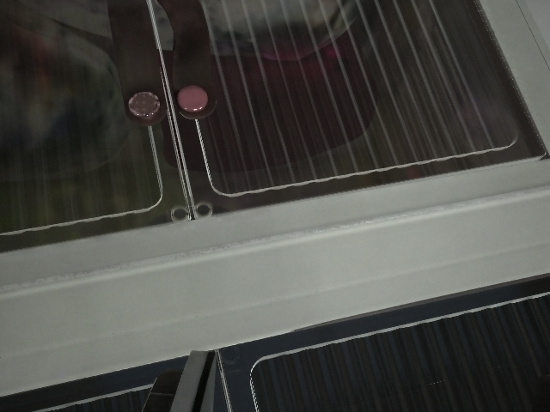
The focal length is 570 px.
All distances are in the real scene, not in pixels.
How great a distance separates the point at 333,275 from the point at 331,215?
31 mm

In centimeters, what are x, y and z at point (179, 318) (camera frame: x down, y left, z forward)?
(4.9, 4.2, 25.0)

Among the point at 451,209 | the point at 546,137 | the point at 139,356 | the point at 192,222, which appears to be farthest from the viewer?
the point at 546,137

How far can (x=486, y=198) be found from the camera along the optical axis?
0.293 meters

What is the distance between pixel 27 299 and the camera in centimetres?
24.4

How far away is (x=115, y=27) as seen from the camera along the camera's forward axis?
28.7cm

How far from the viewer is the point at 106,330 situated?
0.244 m

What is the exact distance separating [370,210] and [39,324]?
160 mm

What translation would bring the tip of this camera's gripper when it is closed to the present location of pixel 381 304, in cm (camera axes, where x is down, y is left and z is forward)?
(-0.4, -2.3, 9.9)

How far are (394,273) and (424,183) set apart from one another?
0.172 feet

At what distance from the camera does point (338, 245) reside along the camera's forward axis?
0.273 metres

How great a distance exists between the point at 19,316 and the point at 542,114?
28.7 cm

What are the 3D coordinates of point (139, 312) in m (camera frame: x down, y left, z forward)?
(0.047, 0.059, 0.248)

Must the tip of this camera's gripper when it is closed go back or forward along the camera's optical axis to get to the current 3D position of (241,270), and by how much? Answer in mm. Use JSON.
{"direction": "forward", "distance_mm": 97}

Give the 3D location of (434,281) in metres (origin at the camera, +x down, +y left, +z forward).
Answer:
(0.036, -0.076, 0.272)

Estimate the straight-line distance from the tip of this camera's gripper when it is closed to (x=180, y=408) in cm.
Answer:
6.5

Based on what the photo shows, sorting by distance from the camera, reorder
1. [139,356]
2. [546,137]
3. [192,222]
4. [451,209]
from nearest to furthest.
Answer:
1. [139,356]
2. [192,222]
3. [451,209]
4. [546,137]

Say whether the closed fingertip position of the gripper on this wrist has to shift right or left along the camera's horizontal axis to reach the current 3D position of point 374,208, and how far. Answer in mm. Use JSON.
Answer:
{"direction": "right", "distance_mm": 23}

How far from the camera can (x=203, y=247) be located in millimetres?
264

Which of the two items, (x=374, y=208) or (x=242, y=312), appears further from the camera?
(x=374, y=208)

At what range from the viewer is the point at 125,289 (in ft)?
0.825

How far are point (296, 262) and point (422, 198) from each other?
74 millimetres

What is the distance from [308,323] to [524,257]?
0.116 m

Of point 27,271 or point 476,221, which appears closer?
point 27,271

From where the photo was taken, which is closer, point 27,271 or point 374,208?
point 27,271

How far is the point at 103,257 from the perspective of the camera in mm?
256

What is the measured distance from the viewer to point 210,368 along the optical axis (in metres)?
0.138
